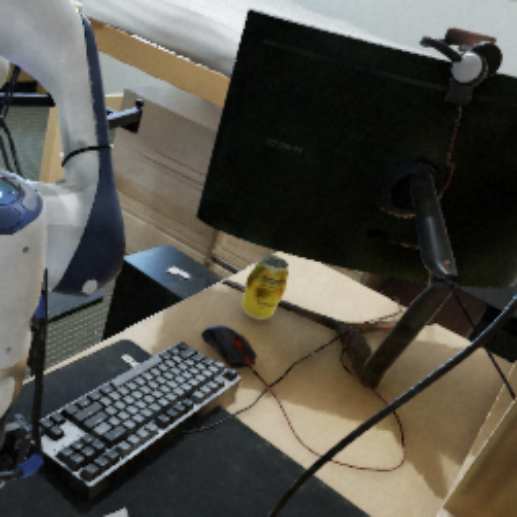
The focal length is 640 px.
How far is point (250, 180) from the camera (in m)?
1.22
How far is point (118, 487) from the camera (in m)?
0.83
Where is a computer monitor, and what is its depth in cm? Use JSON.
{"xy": [380, 134], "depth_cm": 112.1}
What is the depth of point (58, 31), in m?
0.55
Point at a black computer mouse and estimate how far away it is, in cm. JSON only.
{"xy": [233, 347], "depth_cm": 112.4}
